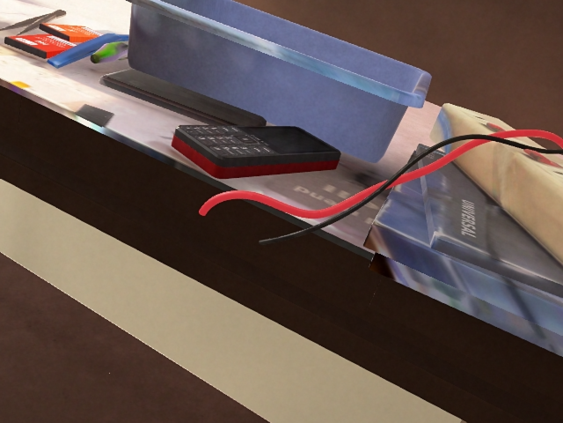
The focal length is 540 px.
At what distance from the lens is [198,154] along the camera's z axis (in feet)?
0.994

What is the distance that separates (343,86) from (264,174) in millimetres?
112

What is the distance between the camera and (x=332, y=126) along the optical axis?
1.330ft

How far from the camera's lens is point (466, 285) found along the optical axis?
0.771 ft

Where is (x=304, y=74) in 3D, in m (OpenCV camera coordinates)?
(0.017, -0.100, 0.397)

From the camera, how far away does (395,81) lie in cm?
56.1

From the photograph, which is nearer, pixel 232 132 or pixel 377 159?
pixel 232 132

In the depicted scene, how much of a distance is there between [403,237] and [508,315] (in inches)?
2.29

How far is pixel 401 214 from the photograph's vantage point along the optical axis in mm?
264

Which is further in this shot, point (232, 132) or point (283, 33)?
point (283, 33)

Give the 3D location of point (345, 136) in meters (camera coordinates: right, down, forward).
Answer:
(0.048, -0.056, 0.405)

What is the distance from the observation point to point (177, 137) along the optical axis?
12.36 inches

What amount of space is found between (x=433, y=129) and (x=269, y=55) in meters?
0.133

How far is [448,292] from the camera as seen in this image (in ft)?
0.805

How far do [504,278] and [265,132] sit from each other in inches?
7.21

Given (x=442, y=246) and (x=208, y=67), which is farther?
(x=208, y=67)

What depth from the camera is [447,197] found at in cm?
29.1
